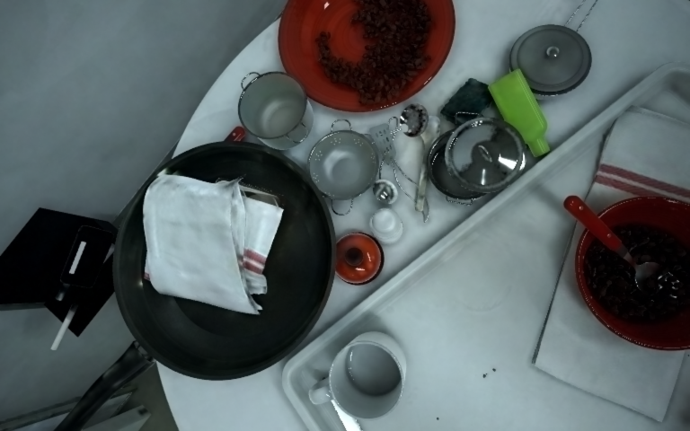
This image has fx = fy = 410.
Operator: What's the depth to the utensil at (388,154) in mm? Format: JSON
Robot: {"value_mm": 565}
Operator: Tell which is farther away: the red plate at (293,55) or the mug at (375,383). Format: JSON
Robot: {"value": "red plate"}
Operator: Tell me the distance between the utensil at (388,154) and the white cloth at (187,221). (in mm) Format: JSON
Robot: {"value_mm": 279}
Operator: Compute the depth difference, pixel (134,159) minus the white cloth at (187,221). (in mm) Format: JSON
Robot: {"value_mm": 249}
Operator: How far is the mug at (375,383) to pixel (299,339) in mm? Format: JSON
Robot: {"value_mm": 115}
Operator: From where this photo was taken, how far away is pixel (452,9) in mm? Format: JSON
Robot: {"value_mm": 569}
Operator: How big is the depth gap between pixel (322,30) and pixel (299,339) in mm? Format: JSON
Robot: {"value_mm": 130}
